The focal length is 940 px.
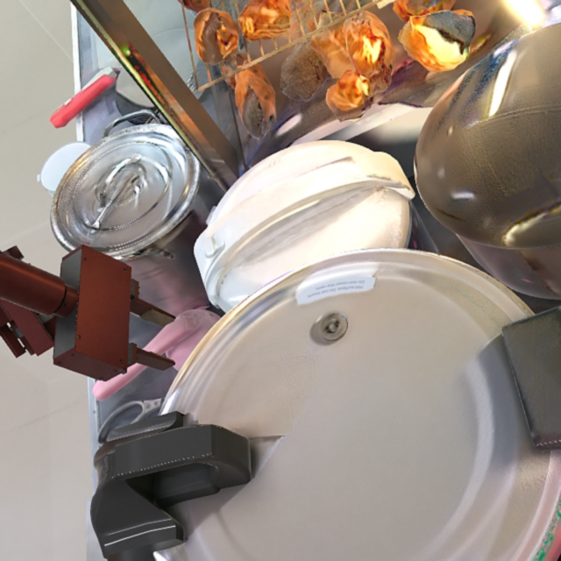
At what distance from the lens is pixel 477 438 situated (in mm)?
713

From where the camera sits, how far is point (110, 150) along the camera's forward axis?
4.295 feet

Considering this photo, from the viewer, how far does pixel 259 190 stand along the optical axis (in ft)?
3.686

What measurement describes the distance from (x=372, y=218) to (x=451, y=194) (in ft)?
0.299

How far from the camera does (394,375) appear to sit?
77.4 centimetres

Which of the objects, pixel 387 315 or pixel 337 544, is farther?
pixel 387 315

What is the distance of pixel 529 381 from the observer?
0.711m

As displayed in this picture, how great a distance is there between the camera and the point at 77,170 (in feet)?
4.319

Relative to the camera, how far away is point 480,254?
3.541ft

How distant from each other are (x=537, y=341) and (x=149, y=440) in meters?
0.321

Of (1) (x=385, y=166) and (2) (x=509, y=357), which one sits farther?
(1) (x=385, y=166)

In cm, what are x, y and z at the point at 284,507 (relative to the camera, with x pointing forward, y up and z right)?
(75.4, -18.3, 0.3)

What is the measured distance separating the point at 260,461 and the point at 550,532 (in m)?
0.242

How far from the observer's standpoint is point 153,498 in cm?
80.6

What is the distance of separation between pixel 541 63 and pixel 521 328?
1.418 ft

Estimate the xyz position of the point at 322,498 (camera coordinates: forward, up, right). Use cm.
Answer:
(74.4, -17.3, 3.3)

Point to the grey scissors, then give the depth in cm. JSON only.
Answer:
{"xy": [156, 405], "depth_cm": 127.6}
